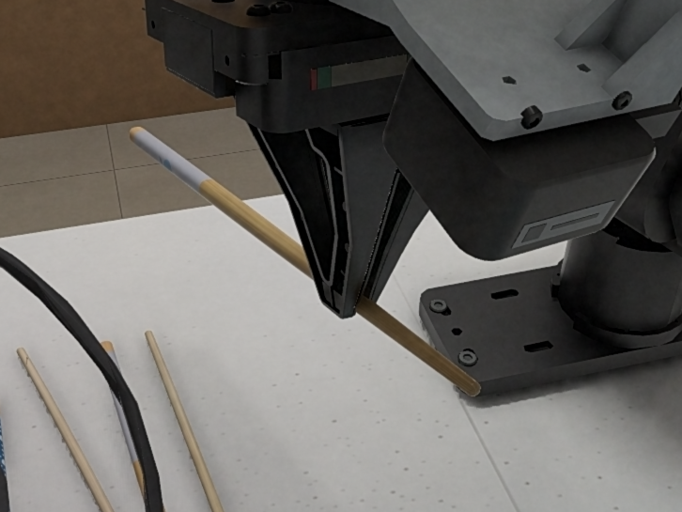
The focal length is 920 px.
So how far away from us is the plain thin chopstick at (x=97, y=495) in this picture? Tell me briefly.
About 397 mm.

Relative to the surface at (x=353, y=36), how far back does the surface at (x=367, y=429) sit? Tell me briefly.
Around 217 mm deeper.

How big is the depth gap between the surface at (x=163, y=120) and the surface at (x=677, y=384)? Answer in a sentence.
Depth difference is 1734 mm.

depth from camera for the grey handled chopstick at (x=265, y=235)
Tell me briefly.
Roughly 329 mm.

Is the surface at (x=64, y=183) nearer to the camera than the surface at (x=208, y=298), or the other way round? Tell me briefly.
Should be the surface at (x=208, y=298).

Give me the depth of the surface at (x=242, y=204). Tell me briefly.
Maybe 348 mm.

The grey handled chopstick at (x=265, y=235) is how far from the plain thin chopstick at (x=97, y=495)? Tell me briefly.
About 152 mm, straight-line.

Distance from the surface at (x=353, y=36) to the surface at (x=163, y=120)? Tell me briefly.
roughly 2043 mm

